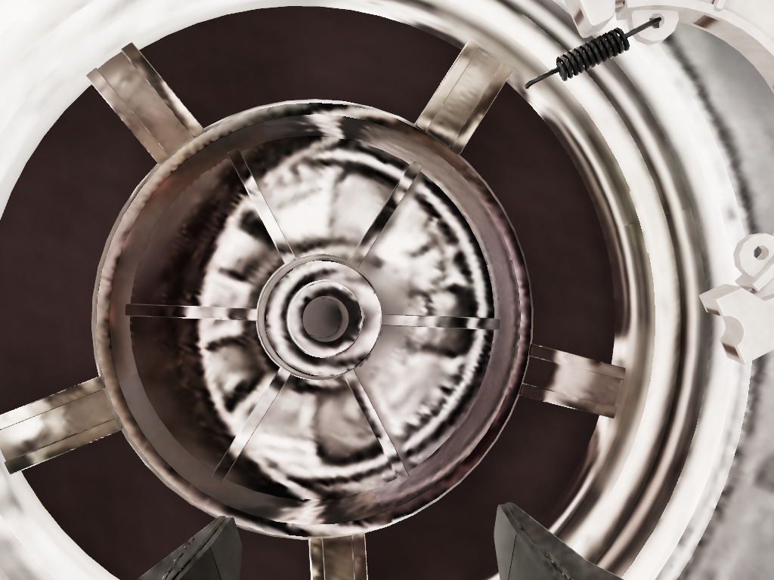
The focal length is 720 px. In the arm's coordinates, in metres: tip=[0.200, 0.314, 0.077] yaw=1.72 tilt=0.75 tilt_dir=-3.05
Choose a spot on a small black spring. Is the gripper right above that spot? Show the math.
Small black spring: at (590, 55)
Going straight down, the gripper lands at: (355, 427)
Error right in the picture ≈ 0.069 m
Error up in the picture ≈ 0.108 m
Picture right, in the arm's axes = (cos(yaw), sin(yaw)) = (cos(1.72), sin(1.72)) = (-0.149, 0.989)
Picture up, in the arm's axes = (-sin(yaw), cos(yaw)) = (-0.989, -0.149)
Move = error right × picture right + error up × picture up = 0.069 × (-0.149, 0.989) + 0.108 × (-0.989, -0.149) = (-0.117, 0.052) m
New position = tip + move = (0.200, 0.314) + (-0.117, 0.052) = (0.083, 0.366) m
Length of the move = √((-0.117)² + 0.052²) = 0.128 m
Lined up (within 0.02 m)? 0.128 ≥ 0.02, so no
